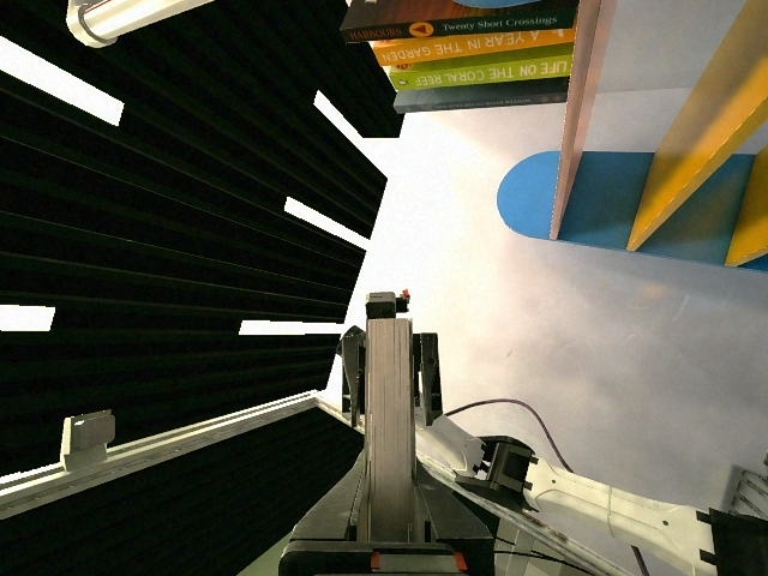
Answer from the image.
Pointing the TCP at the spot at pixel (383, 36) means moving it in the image up.
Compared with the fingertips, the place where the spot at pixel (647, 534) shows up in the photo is lower.
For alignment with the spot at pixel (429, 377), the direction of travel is right.
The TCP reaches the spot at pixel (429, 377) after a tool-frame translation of 5 centimetres to the right, 3 centimetres up and 16 centimetres forward.
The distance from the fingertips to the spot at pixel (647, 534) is 40 centimetres.
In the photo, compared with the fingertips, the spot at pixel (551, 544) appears lower.
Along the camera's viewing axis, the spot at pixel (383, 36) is 27 centimetres out.
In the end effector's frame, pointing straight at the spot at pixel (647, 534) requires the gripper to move down.
